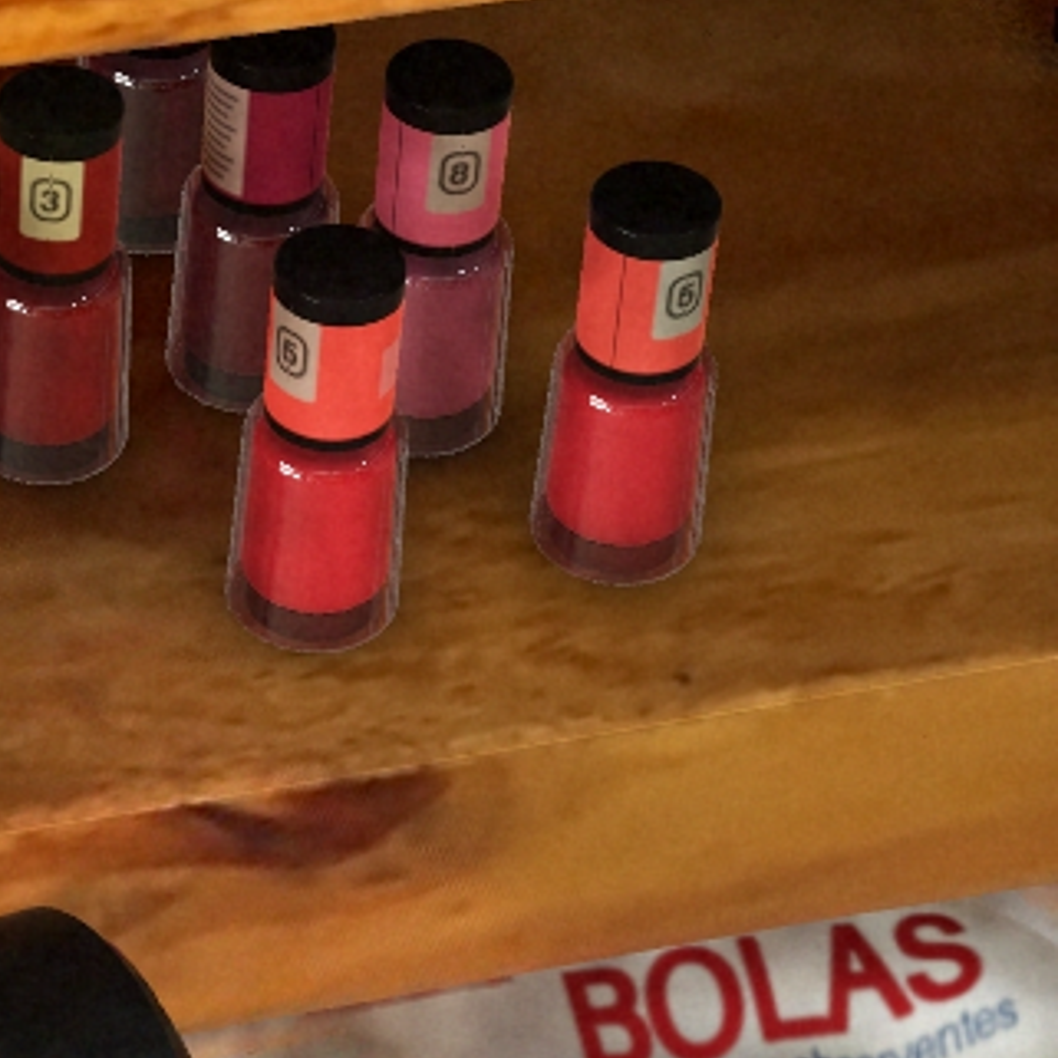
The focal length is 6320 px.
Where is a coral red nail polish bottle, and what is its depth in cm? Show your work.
Pixel: (337, 532)
Edge pixels: (234, 518), (401, 531)
Apparent span = √((401 - 234)² + (531 - 518)²) = 168 px
Physical span ≈ 2.8 cm
Depth = focal length · physical span / apparent span = 6320 · 2.8 / 168 = 105.3 cm
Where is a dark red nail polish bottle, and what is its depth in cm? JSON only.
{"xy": [77, 400], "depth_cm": 109.9}
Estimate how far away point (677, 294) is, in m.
1.056
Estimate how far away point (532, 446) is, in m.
1.122
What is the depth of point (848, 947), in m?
1.221
